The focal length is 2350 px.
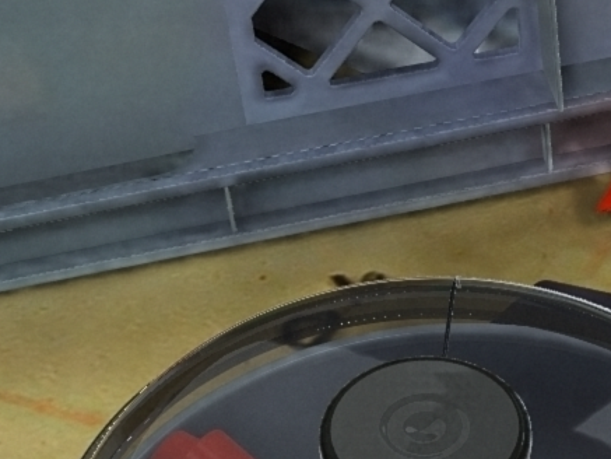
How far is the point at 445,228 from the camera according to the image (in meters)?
0.540

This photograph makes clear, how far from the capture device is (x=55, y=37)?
0.519 meters

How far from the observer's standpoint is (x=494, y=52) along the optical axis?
54.1 centimetres

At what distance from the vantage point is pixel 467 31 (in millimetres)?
536

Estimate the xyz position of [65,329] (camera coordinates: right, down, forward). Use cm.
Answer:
(-5.4, 2.2, 52.9)

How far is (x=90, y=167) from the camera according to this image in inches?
21.32

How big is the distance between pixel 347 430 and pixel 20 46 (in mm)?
195

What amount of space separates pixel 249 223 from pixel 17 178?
0.054 meters

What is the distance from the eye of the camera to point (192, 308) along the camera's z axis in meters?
0.529

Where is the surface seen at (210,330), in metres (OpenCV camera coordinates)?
(-0.021, 0.023, 0.522)

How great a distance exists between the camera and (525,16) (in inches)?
21.03

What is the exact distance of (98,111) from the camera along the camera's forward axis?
53.3 cm

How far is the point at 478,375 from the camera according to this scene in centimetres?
35.8

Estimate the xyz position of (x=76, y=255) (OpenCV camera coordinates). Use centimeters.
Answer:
(-5.3, 0.6, 54.1)

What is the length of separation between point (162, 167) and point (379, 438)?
7.85 inches
